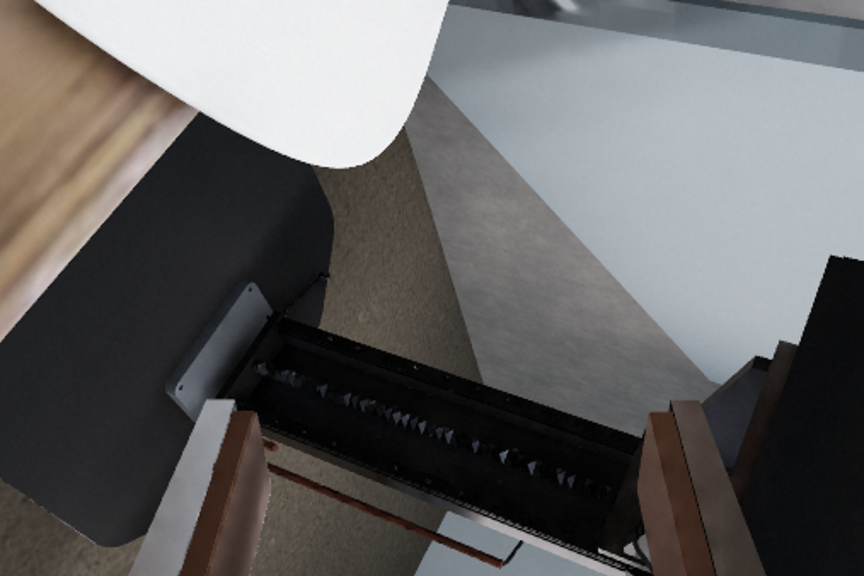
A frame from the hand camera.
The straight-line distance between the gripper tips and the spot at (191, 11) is 3.7 inches.
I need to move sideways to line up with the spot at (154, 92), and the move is 2.4 inches to the left.
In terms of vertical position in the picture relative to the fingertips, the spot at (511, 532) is further down.
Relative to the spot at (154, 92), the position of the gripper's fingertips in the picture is lower.
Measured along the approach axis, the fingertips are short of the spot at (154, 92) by 3.3 inches.
